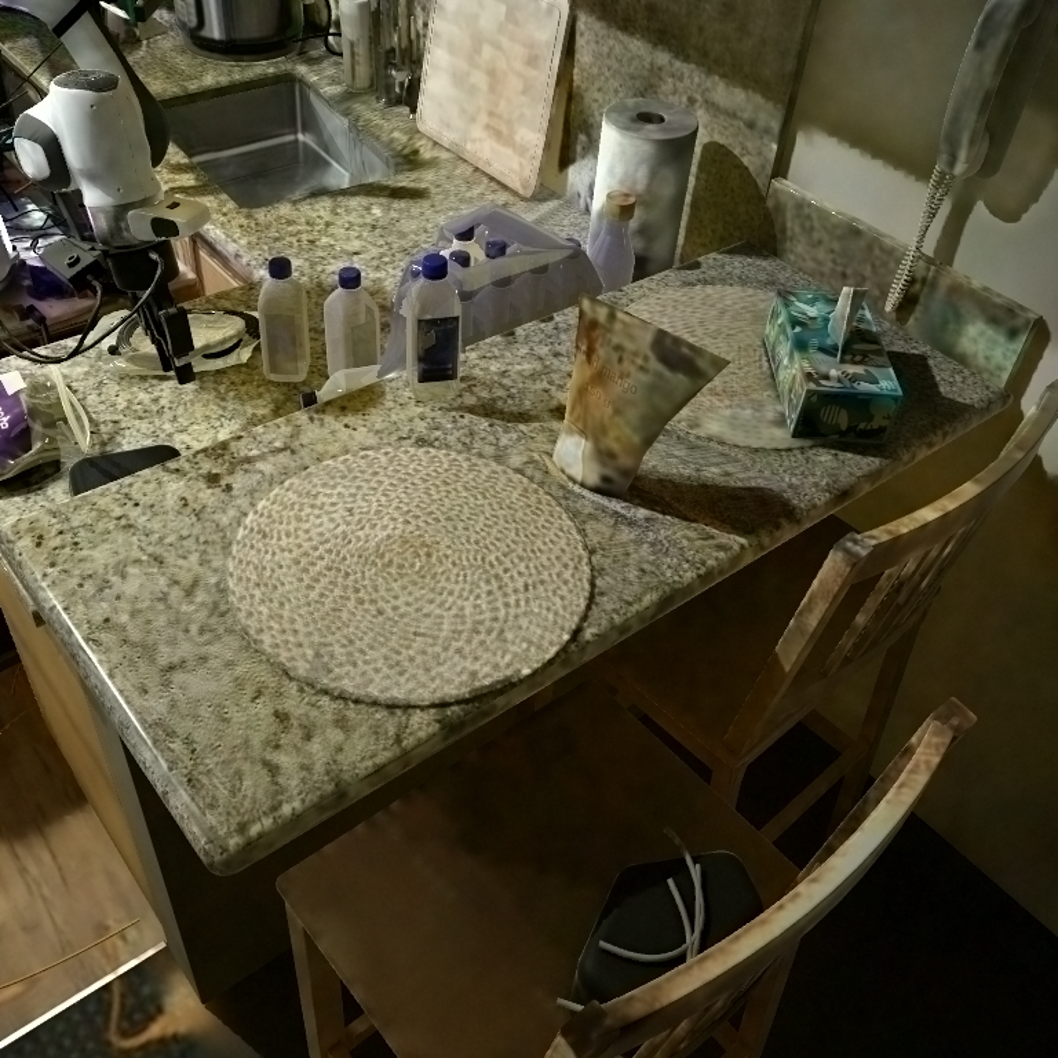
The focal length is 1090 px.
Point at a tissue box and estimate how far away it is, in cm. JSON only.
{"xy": [824, 382], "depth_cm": 131.8}
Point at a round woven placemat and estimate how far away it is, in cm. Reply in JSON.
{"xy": [500, 562], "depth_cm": 116.1}
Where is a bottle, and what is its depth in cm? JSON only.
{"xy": [434, 380], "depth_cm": 134.4}
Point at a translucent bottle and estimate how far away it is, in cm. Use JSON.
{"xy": [287, 327], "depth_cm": 149.4}
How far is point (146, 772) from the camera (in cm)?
96.4
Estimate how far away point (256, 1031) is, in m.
1.732
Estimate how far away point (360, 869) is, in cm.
121.2
